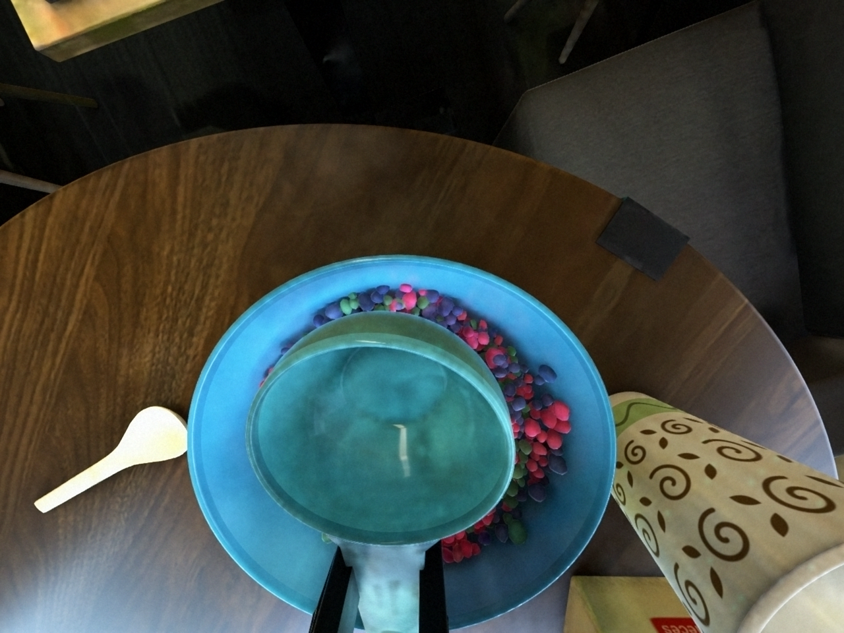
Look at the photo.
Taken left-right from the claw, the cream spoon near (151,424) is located 0.17 m left.
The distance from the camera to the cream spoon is 0.19 m.
